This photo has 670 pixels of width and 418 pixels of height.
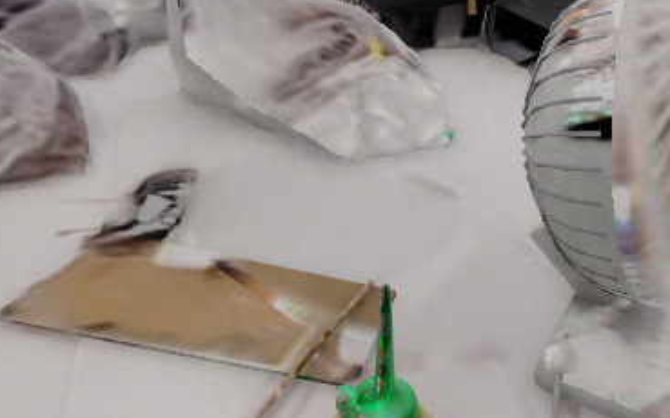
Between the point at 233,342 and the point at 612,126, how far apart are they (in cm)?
24.5

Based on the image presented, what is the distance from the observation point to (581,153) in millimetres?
217

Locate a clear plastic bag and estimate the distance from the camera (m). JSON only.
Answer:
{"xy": [316, 89], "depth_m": 0.534}

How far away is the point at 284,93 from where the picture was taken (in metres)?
0.541

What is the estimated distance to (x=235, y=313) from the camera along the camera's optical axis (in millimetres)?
360

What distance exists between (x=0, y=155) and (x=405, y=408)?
0.462 m

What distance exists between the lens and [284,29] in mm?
586

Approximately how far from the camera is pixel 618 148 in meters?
0.207

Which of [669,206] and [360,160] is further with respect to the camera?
[360,160]

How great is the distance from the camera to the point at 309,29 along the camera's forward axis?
59.6 centimetres

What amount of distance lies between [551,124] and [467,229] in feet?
0.678

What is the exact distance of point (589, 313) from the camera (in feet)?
1.014

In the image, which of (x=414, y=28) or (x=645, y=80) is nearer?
(x=645, y=80)

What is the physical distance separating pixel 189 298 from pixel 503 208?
10.25 inches

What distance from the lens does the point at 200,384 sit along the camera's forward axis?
0.319 meters

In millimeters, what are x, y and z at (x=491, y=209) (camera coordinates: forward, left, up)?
(448, -132, -1)

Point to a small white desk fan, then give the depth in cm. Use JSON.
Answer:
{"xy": [658, 177], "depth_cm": 20.7}

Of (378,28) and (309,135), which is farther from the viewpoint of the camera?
(378,28)

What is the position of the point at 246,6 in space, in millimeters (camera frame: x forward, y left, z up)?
(604, 90, 209)
